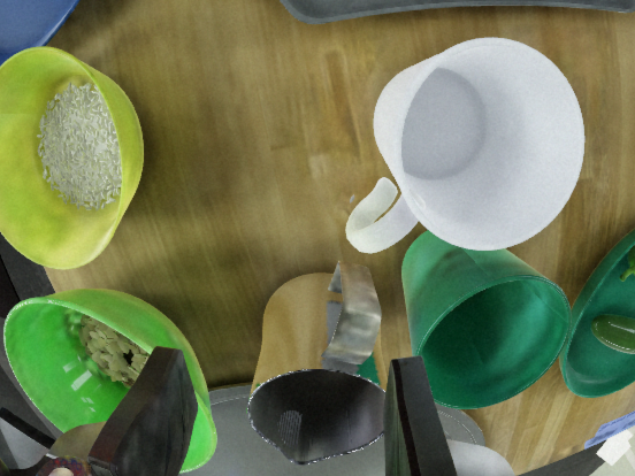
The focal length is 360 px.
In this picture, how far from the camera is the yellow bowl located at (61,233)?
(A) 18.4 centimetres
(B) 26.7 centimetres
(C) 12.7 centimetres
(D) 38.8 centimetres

A

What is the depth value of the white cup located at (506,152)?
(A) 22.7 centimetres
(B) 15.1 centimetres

B

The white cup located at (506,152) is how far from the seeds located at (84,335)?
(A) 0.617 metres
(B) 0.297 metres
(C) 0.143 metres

B

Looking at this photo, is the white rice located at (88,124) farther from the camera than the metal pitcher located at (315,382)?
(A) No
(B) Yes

A

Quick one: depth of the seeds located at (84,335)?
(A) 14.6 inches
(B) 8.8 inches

B

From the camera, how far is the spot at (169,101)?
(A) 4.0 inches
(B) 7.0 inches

B

